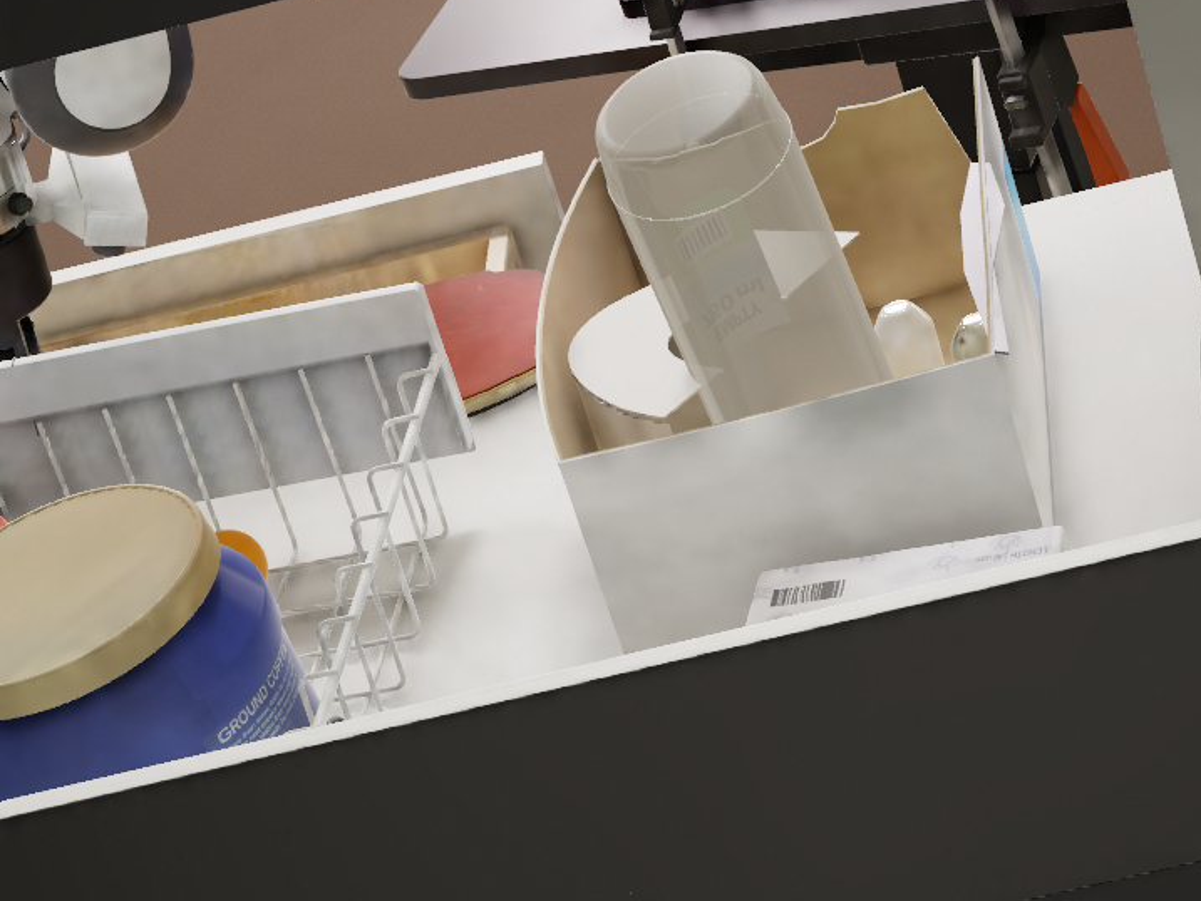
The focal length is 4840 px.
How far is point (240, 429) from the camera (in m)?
2.447
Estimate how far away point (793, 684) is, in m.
1.978
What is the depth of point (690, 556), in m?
2.232
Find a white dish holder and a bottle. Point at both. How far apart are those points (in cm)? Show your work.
White dish holder: pixel (362, 374), depth: about 242.4 cm
Bottle: pixel (766, 236), depth: about 220.2 cm
Gap across the image: about 21.6 cm
Depth gap = 242.4 - 220.2 = 22.2 cm
Total distance = sqrt(gap across the image^2 + depth gap^2) = sqrt(21.6^2 + 22.2^2) = 31.0 cm
